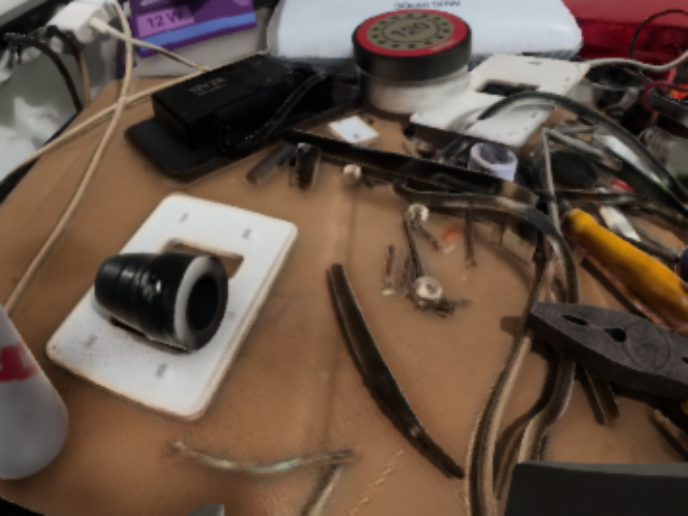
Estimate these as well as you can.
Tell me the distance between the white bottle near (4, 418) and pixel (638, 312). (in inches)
11.0 in.
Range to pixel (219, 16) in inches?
18.1 in.
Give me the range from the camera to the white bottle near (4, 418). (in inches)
5.3 in.
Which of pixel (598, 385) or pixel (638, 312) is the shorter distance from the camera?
Pixel (598, 385).
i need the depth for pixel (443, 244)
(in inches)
10.2 in.
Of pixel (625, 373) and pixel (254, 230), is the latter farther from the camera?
Yes.
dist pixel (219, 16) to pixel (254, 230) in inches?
12.3 in.
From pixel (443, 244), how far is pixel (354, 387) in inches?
3.6 in.
